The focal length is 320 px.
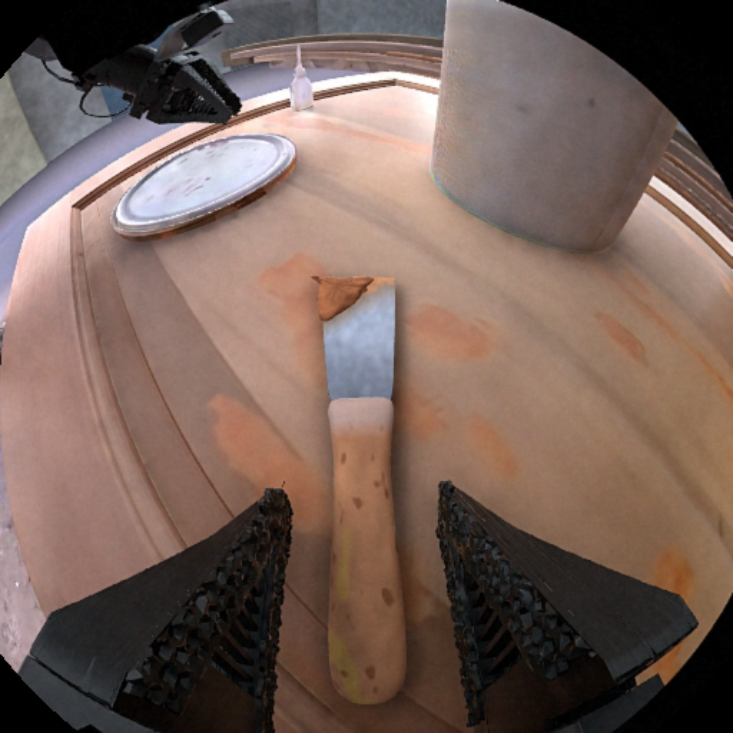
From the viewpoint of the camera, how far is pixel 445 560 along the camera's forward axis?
8.0cm

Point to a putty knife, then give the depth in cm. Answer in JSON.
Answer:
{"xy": [355, 328], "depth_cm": 14.1}

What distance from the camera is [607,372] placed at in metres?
0.134

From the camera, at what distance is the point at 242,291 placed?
0.161 metres

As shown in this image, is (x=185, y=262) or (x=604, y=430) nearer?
(x=604, y=430)

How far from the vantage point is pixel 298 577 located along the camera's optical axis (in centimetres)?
9.5

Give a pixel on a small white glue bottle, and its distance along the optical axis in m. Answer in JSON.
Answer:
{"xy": [305, 96], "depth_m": 0.324}

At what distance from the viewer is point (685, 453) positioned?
10.9 centimetres

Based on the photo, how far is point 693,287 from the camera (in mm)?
178

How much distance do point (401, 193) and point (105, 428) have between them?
0.775ft

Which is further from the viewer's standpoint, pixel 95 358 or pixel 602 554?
pixel 95 358

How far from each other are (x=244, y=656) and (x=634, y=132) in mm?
263

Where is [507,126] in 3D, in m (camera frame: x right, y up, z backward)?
(0.078, 0.133, -0.131)

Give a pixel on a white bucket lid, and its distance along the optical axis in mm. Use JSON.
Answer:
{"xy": [191, 185], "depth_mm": 215}

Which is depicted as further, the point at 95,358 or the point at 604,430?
the point at 95,358

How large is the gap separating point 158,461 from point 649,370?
263 millimetres

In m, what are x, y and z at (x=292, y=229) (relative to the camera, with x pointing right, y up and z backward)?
(-0.047, 0.087, -0.187)

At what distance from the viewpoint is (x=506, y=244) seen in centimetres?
18.1

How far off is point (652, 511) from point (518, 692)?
0.415 feet

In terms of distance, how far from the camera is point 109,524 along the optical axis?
0.310 feet
